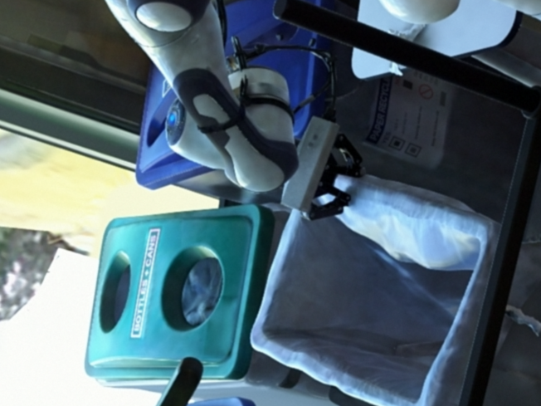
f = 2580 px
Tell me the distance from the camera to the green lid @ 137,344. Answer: about 4.25 m
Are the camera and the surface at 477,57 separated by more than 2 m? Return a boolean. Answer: true
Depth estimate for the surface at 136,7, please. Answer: about 3.17 m
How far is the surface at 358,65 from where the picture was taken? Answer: about 4.06 m
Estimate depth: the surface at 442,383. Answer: about 3.43 m
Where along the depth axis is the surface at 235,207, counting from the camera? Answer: about 4.18 m
